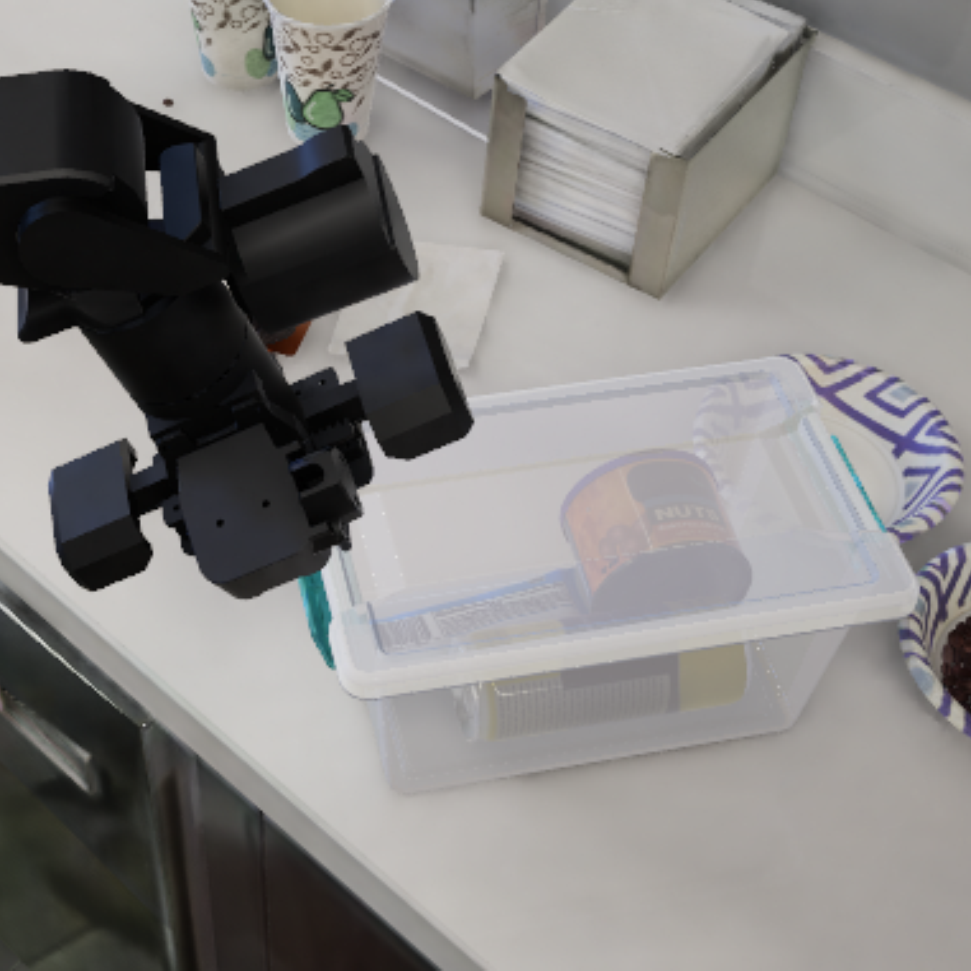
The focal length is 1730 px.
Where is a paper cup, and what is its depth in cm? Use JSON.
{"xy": [330, 34], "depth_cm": 113.1}
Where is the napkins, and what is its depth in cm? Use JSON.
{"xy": [556, 202], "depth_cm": 113.3}
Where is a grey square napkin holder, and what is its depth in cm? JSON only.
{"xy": [717, 200], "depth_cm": 111.1}
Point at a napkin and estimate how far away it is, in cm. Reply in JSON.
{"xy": [679, 42], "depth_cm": 109.0}
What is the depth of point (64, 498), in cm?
75.4
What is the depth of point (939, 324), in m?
1.093
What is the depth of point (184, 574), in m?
0.972
